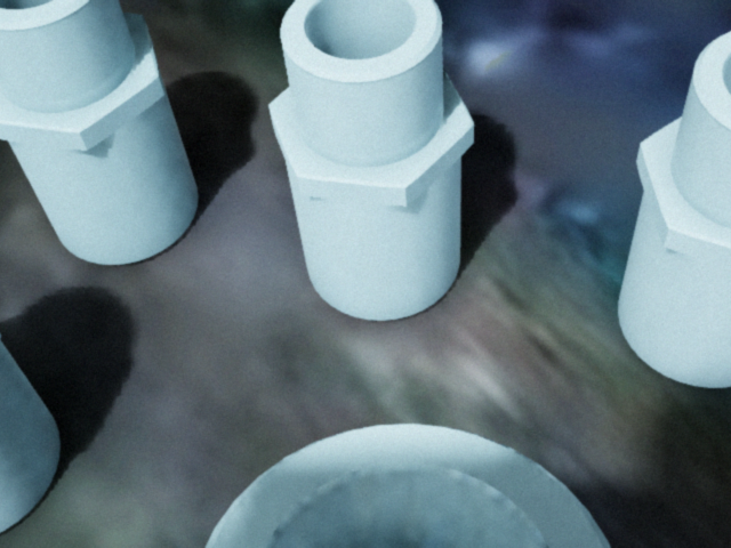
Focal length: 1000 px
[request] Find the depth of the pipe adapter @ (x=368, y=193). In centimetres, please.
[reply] 16.3 cm.
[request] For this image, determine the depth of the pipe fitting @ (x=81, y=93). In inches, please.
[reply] 6.9 in.
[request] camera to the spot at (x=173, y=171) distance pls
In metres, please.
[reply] 0.199 m.
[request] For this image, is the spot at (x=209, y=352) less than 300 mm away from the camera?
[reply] Yes.
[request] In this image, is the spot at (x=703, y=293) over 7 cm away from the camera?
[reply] Yes.
